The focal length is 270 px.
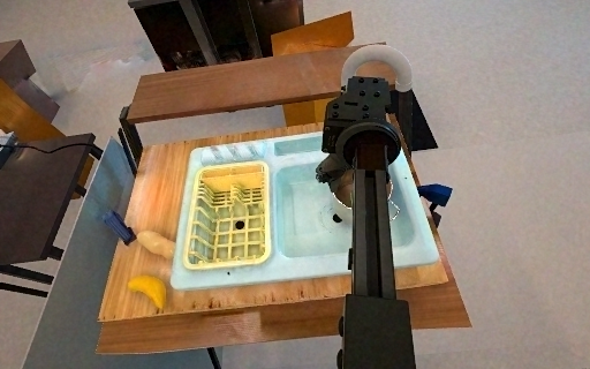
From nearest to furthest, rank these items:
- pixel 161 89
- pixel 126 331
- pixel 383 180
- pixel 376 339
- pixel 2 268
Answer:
pixel 376 339 < pixel 383 180 < pixel 126 331 < pixel 161 89 < pixel 2 268

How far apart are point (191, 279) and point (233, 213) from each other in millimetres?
135

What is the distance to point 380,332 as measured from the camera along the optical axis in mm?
116

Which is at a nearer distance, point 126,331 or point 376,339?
point 376,339

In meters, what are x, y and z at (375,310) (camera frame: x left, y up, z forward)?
(-0.035, -0.056, 0.121)

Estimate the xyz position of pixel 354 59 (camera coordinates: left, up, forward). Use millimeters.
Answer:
(-76, 161, 353)

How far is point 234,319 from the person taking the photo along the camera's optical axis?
0.45 metres

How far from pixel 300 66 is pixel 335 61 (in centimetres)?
8.2

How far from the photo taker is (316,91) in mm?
580

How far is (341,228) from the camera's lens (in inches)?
18.71

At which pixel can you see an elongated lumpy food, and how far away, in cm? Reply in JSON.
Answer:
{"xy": [148, 241], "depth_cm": 49.8}

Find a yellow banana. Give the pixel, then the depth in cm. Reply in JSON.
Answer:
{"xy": [145, 284], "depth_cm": 45.8}

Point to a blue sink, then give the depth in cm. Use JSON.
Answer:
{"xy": [302, 236], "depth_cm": 47.4}

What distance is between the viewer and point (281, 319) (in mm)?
444

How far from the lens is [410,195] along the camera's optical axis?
0.43 meters

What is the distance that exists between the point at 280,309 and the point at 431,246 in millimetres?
255

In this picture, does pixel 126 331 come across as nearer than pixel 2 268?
Yes

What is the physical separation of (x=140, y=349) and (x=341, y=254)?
1.192 ft

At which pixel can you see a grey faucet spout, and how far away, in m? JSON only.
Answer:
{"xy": [356, 60], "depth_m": 0.352}

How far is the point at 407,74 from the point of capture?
1.136ft

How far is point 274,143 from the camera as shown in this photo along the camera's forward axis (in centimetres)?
51.7

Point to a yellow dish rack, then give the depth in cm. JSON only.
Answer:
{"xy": [220, 175], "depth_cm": 49.9}
